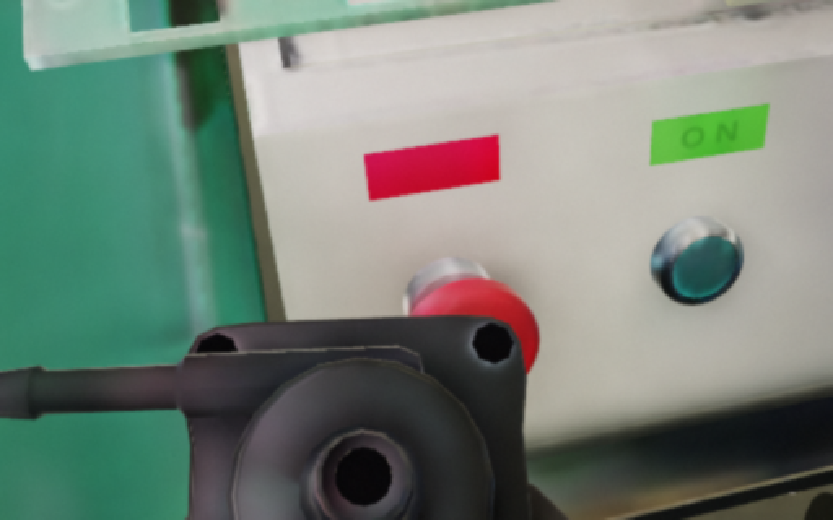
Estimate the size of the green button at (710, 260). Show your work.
Physical size ≈ 2.2 cm
Opposite edges: (679, 292), (729, 242)
Apparent size = sqrt((729 - 679)^2 + (292 - 242)^2) = 71 px
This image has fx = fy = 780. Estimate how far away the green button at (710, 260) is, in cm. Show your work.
Distance from the camera = focal length * physical size / apparent size = 780 * 2.2 / 71 = 24.2 cm
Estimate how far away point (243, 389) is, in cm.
8.8
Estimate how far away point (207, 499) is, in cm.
9.0
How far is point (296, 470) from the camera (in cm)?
8.4
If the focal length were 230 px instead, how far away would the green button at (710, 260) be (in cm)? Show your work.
Distance from the camera = focal length * physical size / apparent size = 230 * 2.2 / 71 = 7.1 cm
